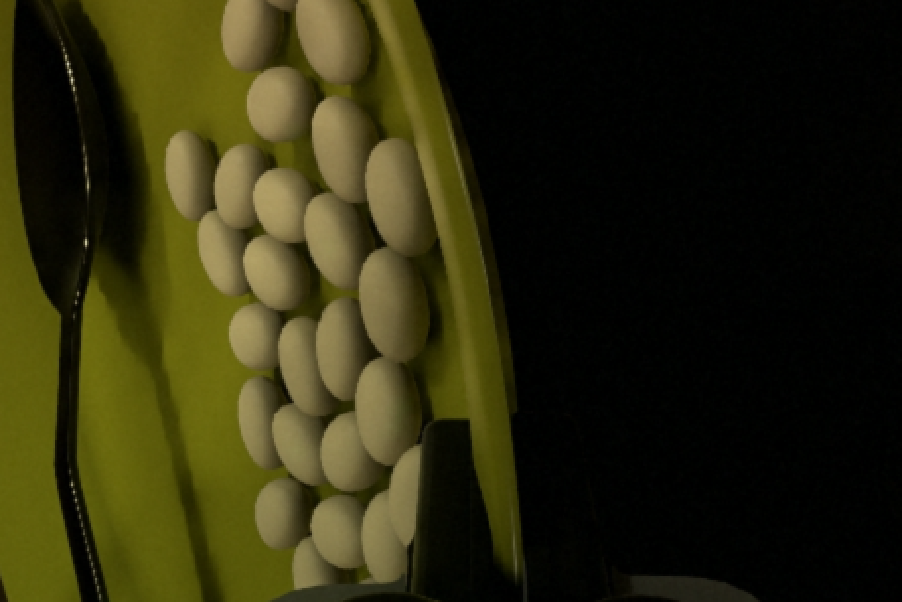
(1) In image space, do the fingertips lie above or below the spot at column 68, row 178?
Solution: below
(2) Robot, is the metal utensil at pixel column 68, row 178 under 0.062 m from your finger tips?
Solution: no
